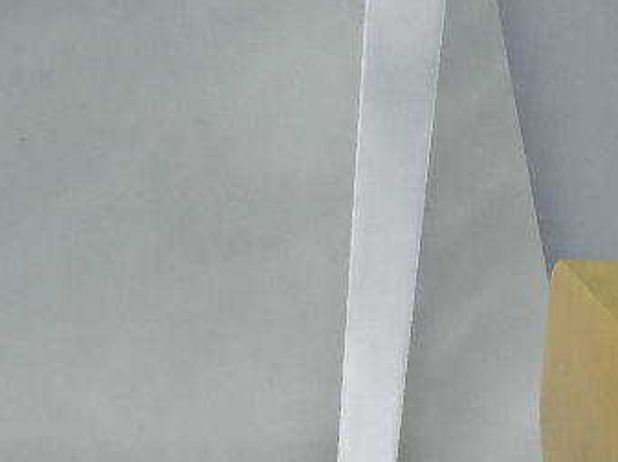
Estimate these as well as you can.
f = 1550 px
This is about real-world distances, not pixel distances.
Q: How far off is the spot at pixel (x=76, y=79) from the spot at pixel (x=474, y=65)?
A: The 3D distance between the spot at pixel (x=474, y=65) and the spot at pixel (x=76, y=79) comes to 7.3 cm.
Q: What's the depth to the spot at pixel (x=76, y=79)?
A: The depth of the spot at pixel (x=76, y=79) is 28.4 cm.
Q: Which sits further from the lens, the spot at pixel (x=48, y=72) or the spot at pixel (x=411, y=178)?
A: Measured from the camera, the farther of the spot at pixel (x=411, y=178) and the spot at pixel (x=48, y=72) is the spot at pixel (x=48, y=72).
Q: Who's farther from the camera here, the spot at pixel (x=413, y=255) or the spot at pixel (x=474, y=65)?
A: Looking at the spot at pixel (x=413, y=255) and the spot at pixel (x=474, y=65), the one further back is the spot at pixel (x=474, y=65).
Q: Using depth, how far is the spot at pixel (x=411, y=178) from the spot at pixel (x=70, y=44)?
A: Taking depth into account, the spot at pixel (x=411, y=178) and the spot at pixel (x=70, y=44) are 15.0 cm apart.
